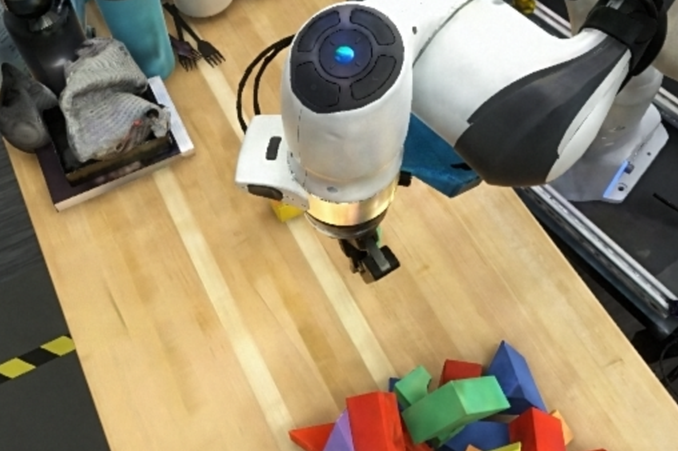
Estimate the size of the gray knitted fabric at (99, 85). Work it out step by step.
Real size ≈ 16.0 cm
Edge pixels: (81, 43), (129, 150)
Apparent size = √((129 - 81)² + (150 - 43)²) = 117 px
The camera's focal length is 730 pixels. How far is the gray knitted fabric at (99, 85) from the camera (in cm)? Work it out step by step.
Distance from the camera = focal length · real size / apparent size = 730 · 16.0 / 117 = 99.8 cm
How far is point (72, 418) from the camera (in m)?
1.870
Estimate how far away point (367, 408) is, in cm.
71.3
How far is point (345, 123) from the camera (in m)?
0.435
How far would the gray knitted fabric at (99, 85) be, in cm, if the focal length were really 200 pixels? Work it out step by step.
Distance from the camera = focal length · real size / apparent size = 200 · 16.0 / 117 = 27.4 cm
